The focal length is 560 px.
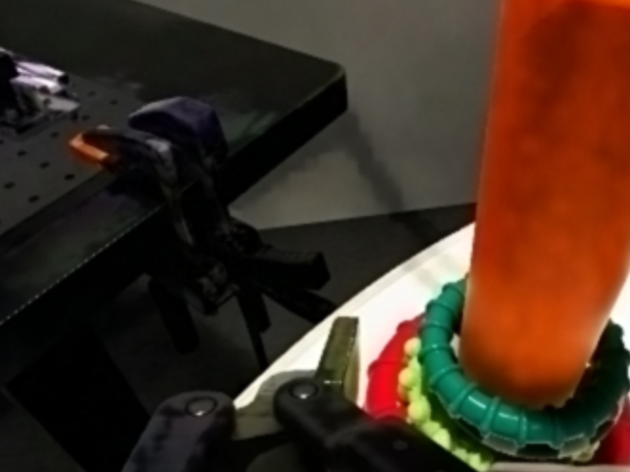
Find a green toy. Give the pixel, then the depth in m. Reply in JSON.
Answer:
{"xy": [429, 330], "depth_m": 0.163}

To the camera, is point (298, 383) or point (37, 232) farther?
point (37, 232)

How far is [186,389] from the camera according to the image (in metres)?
1.516

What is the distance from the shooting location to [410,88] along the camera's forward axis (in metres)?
1.584

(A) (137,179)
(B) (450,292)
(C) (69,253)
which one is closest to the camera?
(B) (450,292)

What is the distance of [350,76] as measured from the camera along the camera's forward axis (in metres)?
1.554

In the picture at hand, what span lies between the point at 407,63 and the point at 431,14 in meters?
0.147

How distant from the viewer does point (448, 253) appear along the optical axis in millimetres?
299

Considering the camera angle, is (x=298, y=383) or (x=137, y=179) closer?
(x=298, y=383)

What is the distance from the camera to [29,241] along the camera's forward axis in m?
0.375

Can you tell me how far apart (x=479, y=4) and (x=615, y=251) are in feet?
4.925

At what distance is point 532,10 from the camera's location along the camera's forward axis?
0.273 ft

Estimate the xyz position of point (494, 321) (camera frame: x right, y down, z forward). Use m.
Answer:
(0.045, 0.021, 0.133)

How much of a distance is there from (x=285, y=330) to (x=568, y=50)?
1.560 m

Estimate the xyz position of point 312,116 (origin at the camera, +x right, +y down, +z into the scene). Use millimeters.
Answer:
(2, -100, 478)

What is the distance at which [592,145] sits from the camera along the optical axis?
88mm

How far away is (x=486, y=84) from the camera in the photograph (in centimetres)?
158.4

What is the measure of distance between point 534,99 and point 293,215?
1802 millimetres
